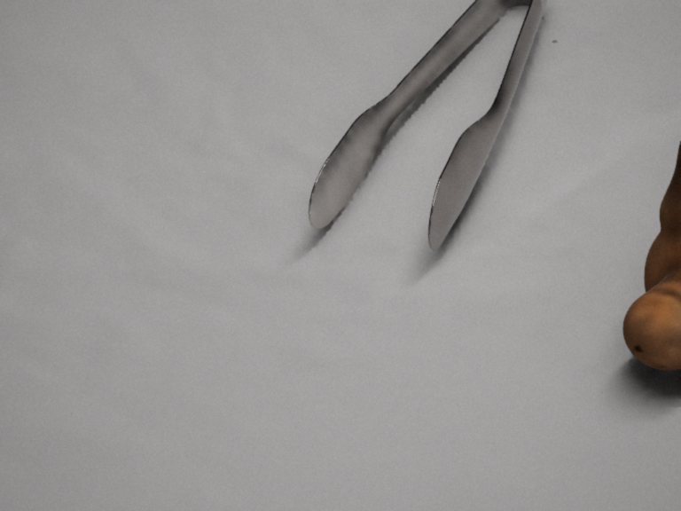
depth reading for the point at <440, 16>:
108 centimeters
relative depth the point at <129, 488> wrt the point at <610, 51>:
-24 centimeters
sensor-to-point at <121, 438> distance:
83 centimeters
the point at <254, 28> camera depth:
108 centimeters
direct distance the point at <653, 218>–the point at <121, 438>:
25 centimeters
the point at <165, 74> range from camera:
104 centimeters
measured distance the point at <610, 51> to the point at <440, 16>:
9 centimeters
